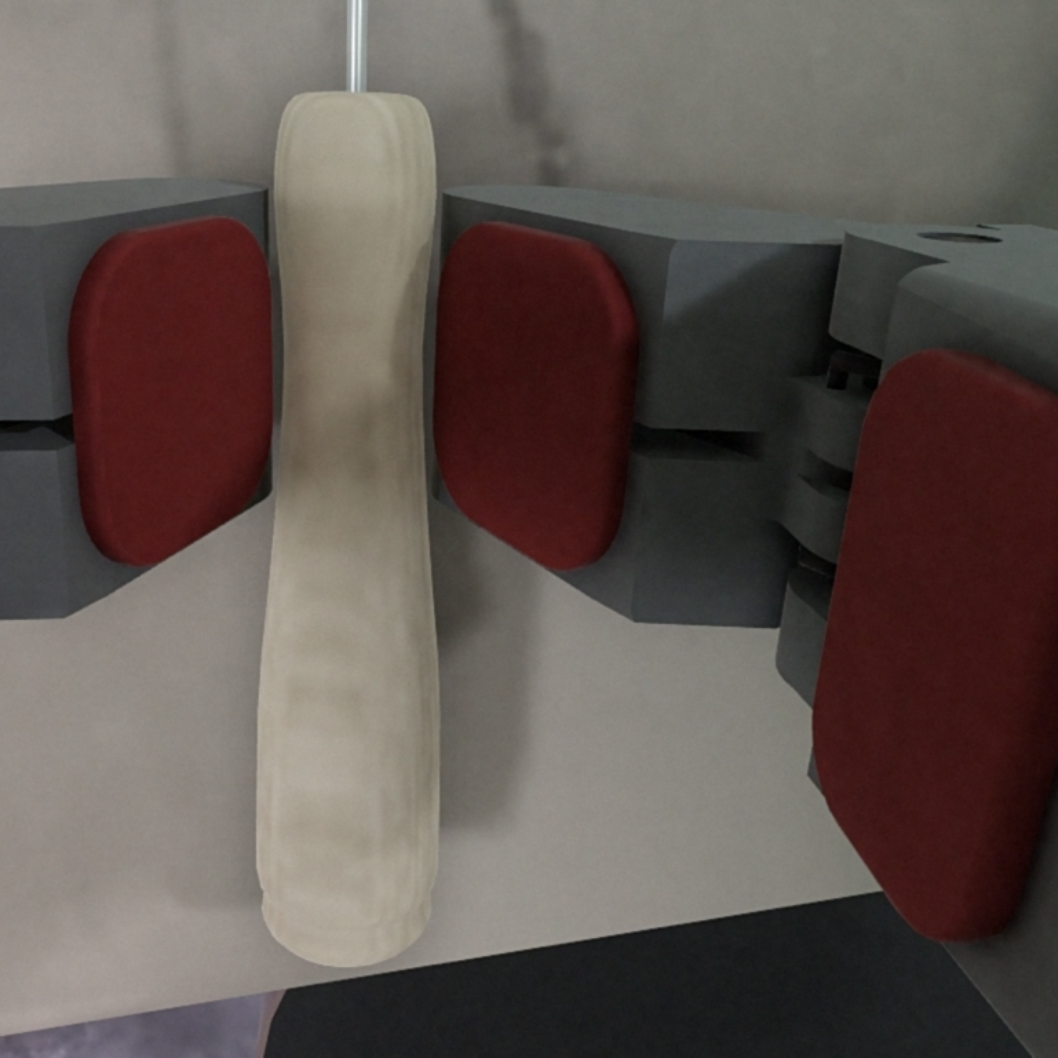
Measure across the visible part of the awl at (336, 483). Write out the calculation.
Actual size ≈ 1.7 cm
Endpoints: (277, 483), (425, 483)
Apparent size = 425 - 277 = 148 px
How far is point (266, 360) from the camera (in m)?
0.123
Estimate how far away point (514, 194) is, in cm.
12.4
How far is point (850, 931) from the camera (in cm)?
47.5
